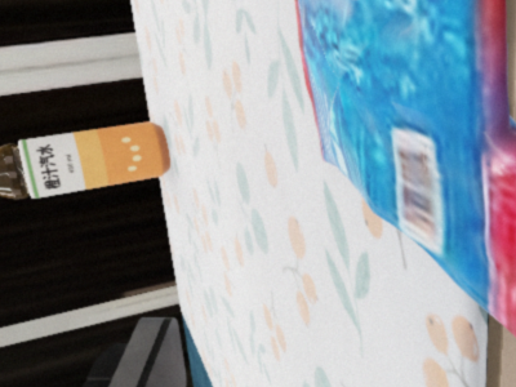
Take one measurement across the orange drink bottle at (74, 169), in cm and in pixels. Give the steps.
Physical size ≈ 6.2 cm
Edges: (69, 133), (77, 190)
Apparent size = √((77 − 69)² + (190 − 133)²) = 58 px
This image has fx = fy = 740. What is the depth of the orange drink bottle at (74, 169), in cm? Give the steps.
Distance = focal length × physical size / apparent size = 740 × 6.2 / 58 = 79.1 cm
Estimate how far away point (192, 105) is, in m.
0.646
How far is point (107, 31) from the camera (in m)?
1.064
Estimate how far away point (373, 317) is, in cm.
35.6
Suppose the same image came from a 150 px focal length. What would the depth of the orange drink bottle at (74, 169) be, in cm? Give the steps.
Distance = focal length × physical size / apparent size = 150 × 6.2 / 58 = 16.0 cm
